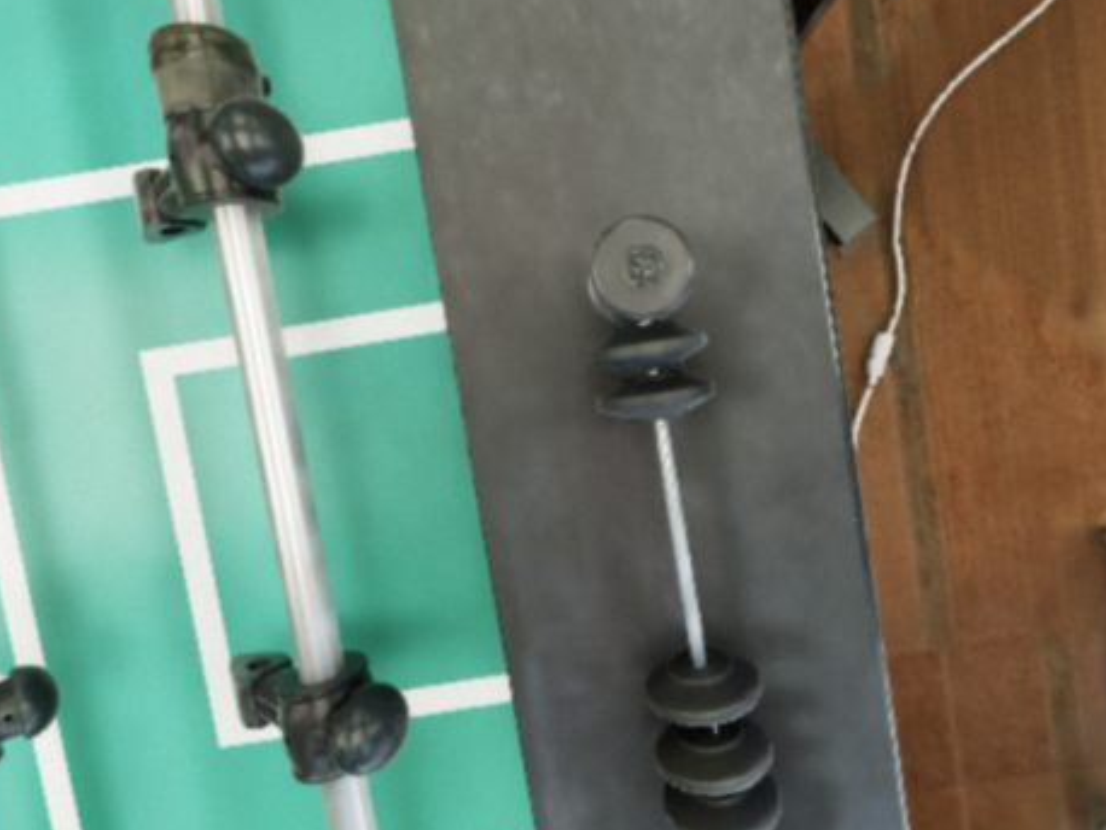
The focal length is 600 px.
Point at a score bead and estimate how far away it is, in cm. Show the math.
Position in the image: (718, 751)
Endpoints: (657, 761), (772, 752)
Apparent span = sqrt((772 - 657)**2 + (761 - 752)**2) = 115 px
Physical span ~ 3.1 cm
Distance from the camera = focal length * physical span / apparent span = 600 * 3.1 / 115 = 16.2 cm
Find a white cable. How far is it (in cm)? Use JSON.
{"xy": [885, 346], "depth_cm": 102.1}
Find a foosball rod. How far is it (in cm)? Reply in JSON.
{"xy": [233, 150], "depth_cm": 19.2}
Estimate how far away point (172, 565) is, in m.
0.30
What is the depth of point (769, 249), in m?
0.18
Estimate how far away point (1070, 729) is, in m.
1.08
